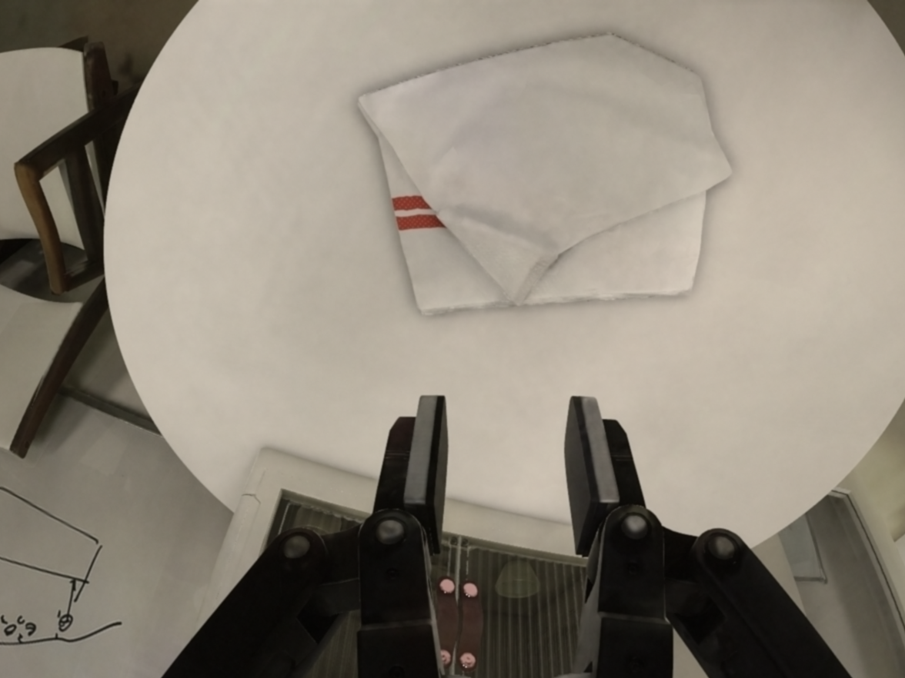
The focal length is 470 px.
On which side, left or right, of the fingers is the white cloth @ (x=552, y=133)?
right

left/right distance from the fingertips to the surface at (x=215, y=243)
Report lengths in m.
left 0.219 meters

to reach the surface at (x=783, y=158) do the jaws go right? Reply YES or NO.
YES

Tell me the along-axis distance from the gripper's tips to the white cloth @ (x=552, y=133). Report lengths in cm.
21.0 centimeters

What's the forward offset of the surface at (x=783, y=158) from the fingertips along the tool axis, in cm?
21.8 centimeters

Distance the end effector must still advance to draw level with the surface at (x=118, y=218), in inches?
9.0 inches

